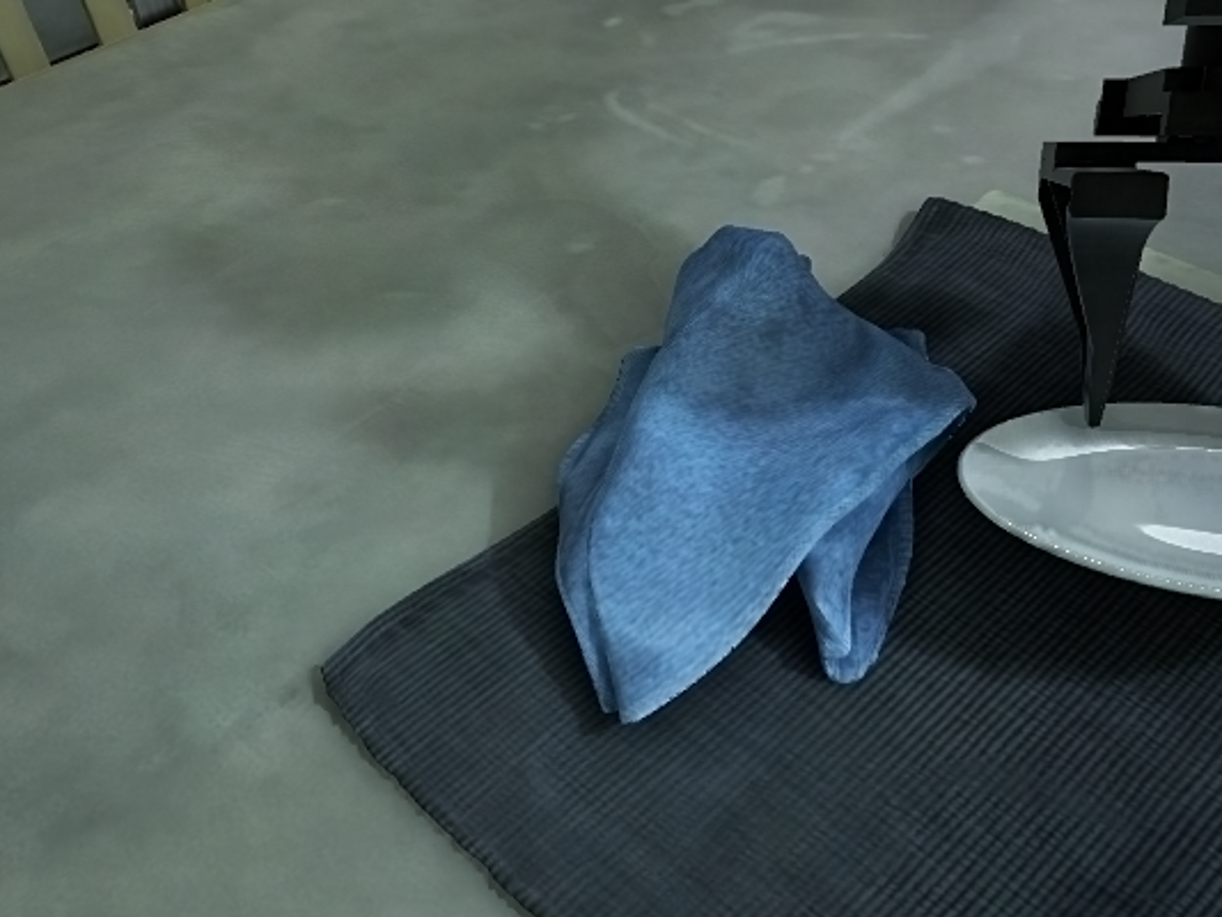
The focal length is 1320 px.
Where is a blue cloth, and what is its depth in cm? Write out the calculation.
Location: (734, 404)
Opposite edges: (598, 416), (899, 598)
Apparent size = sqrt((899 - 598)**2 + (598 - 416)**2) = 352 px
Real size ~ 11.5 cm
Depth = focal length * real size / apparent size = 1320 * 11.5 / 352 = 43.1 cm
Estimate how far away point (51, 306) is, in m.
0.544
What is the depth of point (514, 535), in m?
0.419
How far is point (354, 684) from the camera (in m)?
0.380
